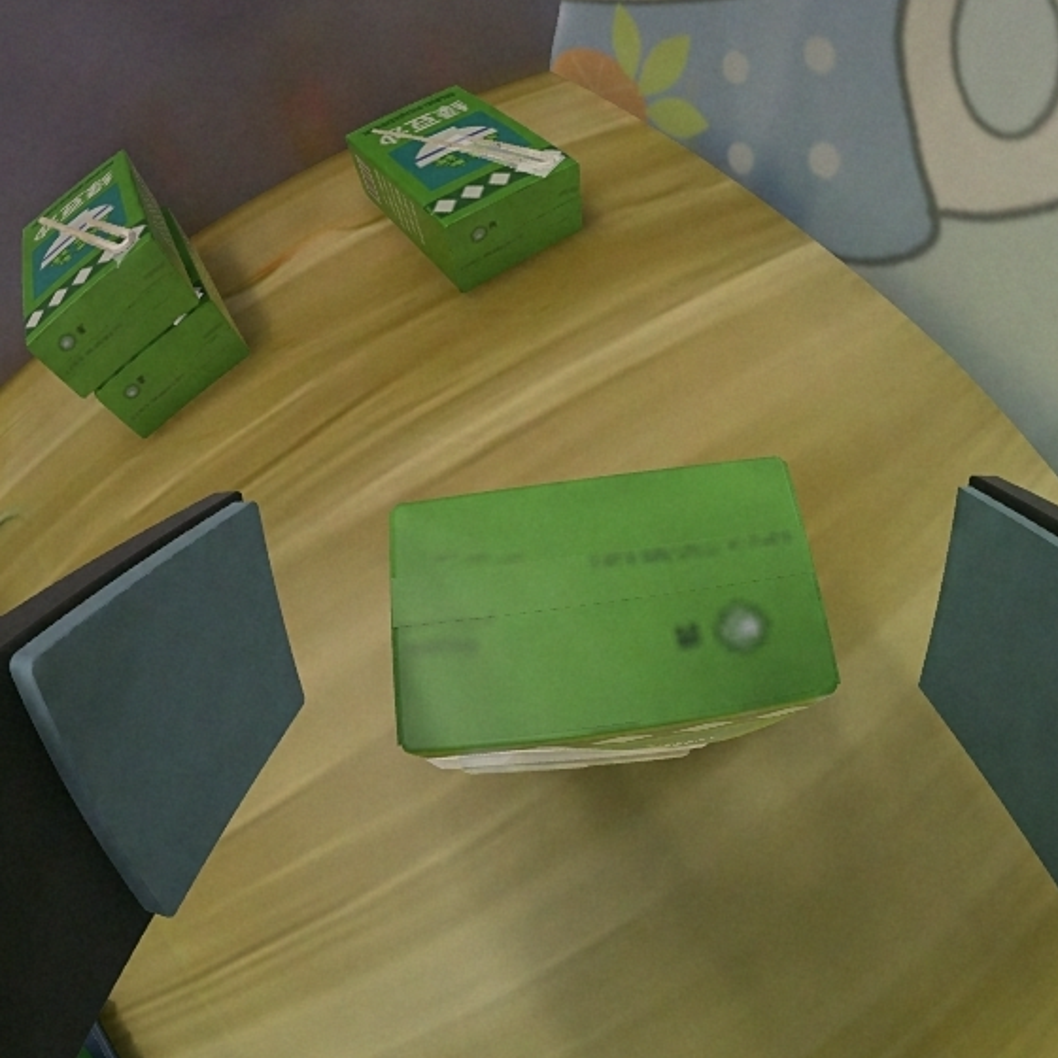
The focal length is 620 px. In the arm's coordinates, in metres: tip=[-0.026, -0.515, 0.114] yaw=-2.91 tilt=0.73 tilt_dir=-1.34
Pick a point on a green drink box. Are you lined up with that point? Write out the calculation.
Green drink box: at (509, 174)
Going straight down, the gripper lands at: (609, 636)
Gap right in the image ≈ -0.034 m
Gap up in the image ≈ 0.194 m
Image right, in the arm's axes = (cos(yaw), sin(yaw)) = (cos(-2.91), sin(-2.91)) = (-0.973, -0.230)
Image up, in the arm's axes = (-sin(yaw), cos(yaw)) = (0.230, -0.973)
Move = gap right × image right + gap up × image up = -0.034 × (-0.973, -0.230) + 0.194 × (0.230, -0.973) = (0.078, -0.181) m
New position = tip + move = (-0.026, -0.515) + (0.078, -0.181) = (0.052, -0.696) m
Distance to move = √(0.078² + (-0.181)²) = 0.197 m
Lined up (within 0.02 m)? 0.197 ≥ 0.02, so no
